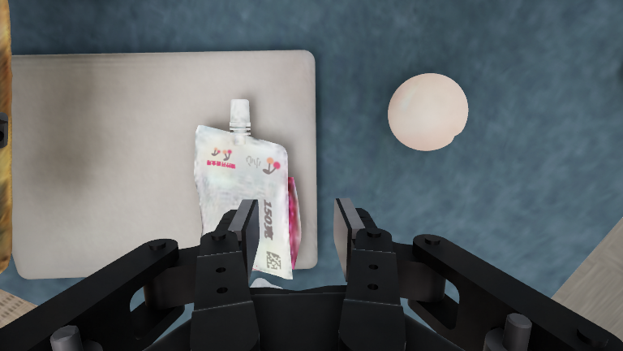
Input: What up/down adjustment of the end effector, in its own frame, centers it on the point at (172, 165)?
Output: Down by 1.3 cm.
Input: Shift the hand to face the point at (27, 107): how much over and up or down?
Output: Left by 23.1 cm, then up by 3.9 cm.
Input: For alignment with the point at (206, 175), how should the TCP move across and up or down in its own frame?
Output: Left by 7.6 cm, then down by 1.5 cm.
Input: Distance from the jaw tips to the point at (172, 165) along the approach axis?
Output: 16.6 cm.
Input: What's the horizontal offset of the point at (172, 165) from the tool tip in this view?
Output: Left by 11.3 cm.
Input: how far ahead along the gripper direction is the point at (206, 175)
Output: 13.9 cm.
